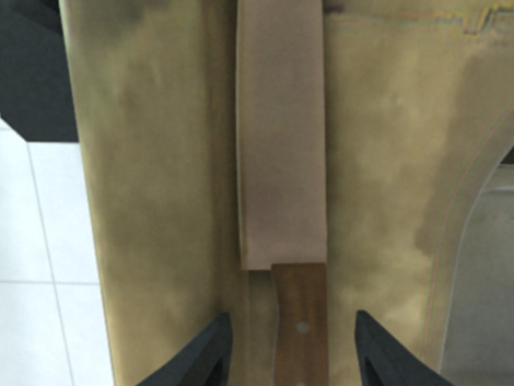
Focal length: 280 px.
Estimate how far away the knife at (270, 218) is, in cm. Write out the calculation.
Physical span: about 3.2 cm
Edge pixels: (238, 219), (325, 217)
Span in the image = sqrt((325 - 238)^2 + (219 - 217)^2) = 87 px
Distance from the camera = focal length * physical span / span in the image = 280 * 3.2 / 87 = 10.3 cm
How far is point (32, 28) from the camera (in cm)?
69.6
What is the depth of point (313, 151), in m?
0.097
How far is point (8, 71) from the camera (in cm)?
72.1
